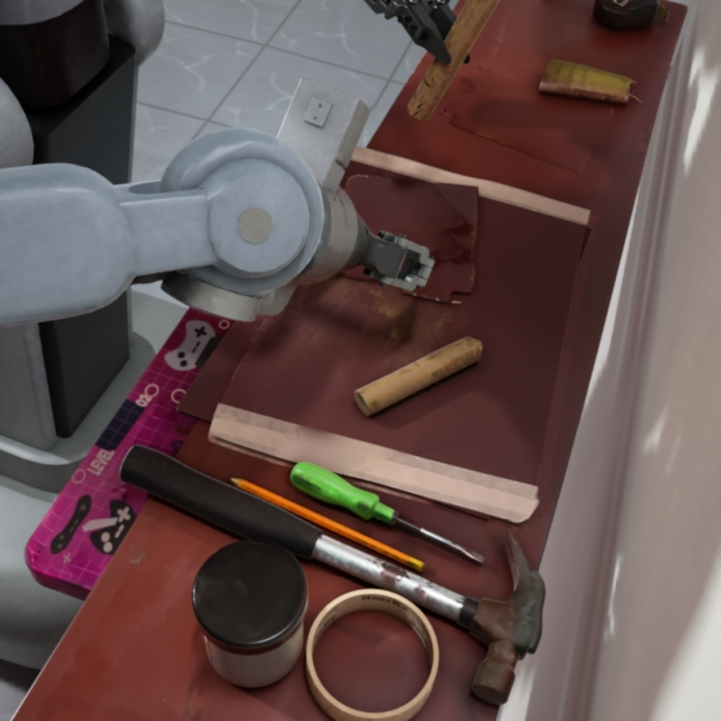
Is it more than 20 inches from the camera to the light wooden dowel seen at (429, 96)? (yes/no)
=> yes
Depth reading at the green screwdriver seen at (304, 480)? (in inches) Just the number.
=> 27.0
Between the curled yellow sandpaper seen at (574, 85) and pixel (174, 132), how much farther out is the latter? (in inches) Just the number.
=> 41.1
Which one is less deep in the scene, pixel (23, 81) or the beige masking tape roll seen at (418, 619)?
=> beige masking tape roll seen at (418, 619)
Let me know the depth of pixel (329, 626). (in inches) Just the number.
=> 24.9
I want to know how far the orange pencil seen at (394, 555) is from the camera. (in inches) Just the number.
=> 26.2
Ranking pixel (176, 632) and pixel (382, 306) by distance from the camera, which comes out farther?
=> pixel (382, 306)
